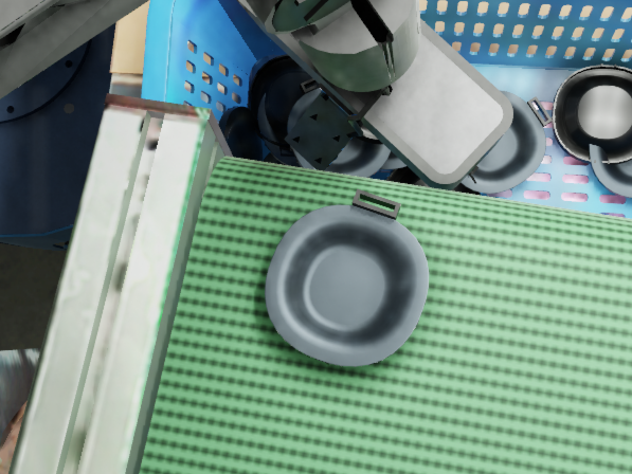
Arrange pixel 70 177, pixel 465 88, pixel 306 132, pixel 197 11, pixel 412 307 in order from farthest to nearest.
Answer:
pixel 70 177, pixel 197 11, pixel 306 132, pixel 465 88, pixel 412 307

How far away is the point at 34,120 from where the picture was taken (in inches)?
43.37

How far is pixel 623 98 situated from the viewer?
1.864 feet

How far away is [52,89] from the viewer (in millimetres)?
1092

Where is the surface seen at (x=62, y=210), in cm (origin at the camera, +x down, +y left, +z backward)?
(-3.1, 29.5, -108.9)

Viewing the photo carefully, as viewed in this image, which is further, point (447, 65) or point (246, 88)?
point (246, 88)

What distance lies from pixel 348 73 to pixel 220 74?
0.233 meters

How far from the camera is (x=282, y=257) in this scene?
1.194 feet

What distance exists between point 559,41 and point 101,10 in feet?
1.159

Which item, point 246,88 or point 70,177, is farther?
point 70,177

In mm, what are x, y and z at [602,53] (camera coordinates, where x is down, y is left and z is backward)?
(-110, -172, -565)

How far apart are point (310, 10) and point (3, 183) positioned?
904mm

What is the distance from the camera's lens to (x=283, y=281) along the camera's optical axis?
36.2 cm

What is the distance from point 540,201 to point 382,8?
12.19 inches

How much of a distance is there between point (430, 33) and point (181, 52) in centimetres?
16.0

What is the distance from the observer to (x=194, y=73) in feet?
1.711

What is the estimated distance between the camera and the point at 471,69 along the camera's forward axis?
397 mm

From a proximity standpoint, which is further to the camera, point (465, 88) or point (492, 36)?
point (492, 36)

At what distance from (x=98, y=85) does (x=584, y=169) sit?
68.2cm

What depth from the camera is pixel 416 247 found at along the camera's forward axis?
0.362 m

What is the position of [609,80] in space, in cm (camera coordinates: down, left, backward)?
(-9.5, -17.9, -57.4)

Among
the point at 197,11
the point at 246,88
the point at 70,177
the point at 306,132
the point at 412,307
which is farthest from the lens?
the point at 70,177

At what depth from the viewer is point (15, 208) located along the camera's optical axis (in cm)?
109.4
